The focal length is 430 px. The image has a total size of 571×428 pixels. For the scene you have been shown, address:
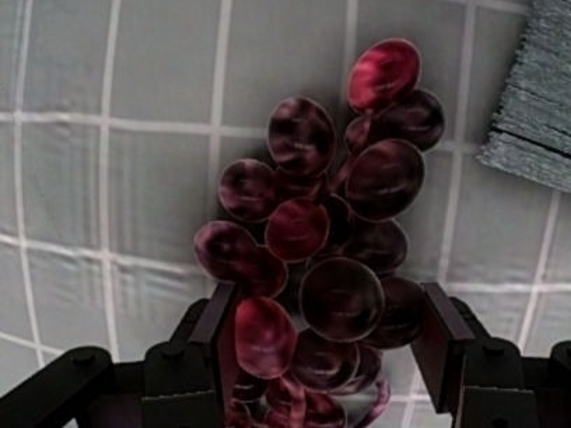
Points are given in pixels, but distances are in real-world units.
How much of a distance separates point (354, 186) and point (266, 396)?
0.262ft

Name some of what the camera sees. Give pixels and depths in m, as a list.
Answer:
- dark red grapes (391, 107): 0.110 m

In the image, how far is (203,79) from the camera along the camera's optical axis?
128 millimetres

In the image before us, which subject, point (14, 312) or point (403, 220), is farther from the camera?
point (14, 312)

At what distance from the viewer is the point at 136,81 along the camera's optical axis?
0.13m

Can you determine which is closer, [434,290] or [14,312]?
[434,290]

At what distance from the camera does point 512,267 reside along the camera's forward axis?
136 mm

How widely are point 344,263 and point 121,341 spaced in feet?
0.33

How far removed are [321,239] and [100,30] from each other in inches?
3.91

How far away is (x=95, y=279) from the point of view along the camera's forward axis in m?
0.15

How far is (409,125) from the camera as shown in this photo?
10.6 centimetres

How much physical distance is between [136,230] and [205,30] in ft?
0.23

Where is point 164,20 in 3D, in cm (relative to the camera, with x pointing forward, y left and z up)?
(12.5, 3.9, 6.1)

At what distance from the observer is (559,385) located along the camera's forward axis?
0.07 metres

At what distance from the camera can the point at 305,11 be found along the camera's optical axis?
0.397 feet

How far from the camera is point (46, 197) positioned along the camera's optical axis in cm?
14.3

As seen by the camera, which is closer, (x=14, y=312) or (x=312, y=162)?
(x=312, y=162)

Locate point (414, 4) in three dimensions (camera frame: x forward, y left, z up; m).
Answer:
(0.118, -0.039, 0.064)
